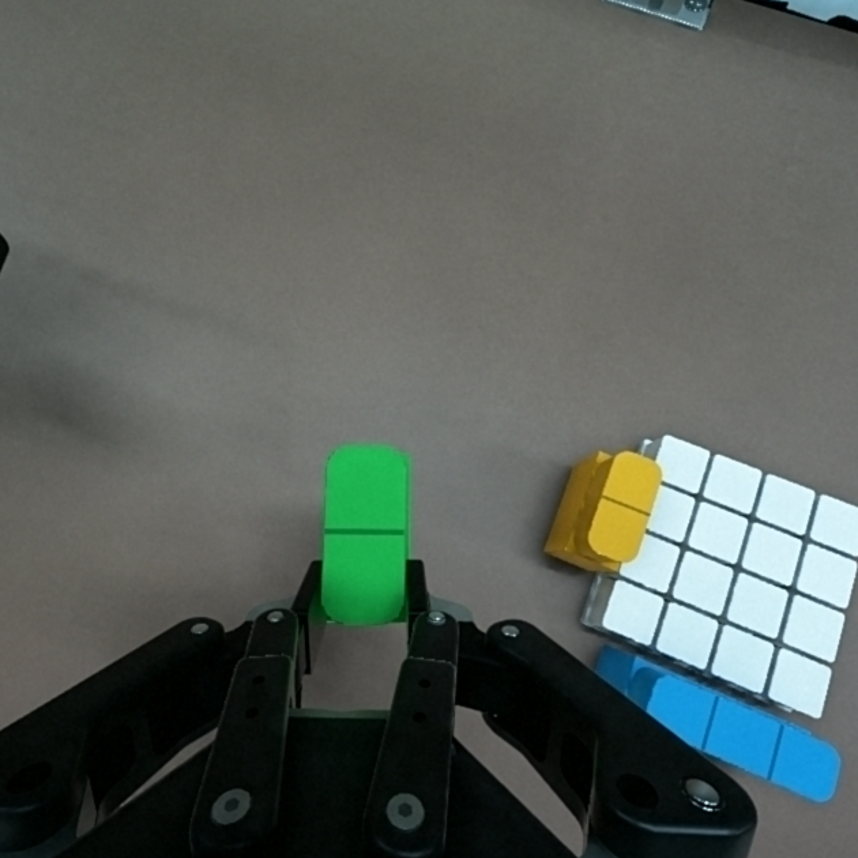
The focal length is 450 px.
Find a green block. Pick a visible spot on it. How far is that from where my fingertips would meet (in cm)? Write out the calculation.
Where the fingertips would meet: pixel (367, 586), depth ≈ 16.7 cm
Green block: pixel (380, 507), depth ≈ 14.8 cm
Forward = object depth − fingertip depth = 14.8 − 16.7 = -1.9 cm
Right of the fingertips ≈ 0.5 cm
Down from the fingertips ≈ -3.0 cm
Straight-line distance = √(forward² + right² + down²) = √((-1.9)² + 0.5² + (-3.0)²) = 3.6 cm
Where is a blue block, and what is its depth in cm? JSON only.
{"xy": [760, 742], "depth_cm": 21.4}
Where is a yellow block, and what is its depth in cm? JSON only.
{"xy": [594, 518], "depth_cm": 23.6}
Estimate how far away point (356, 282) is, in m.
0.327
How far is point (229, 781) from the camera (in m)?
0.069
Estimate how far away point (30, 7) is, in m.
0.381
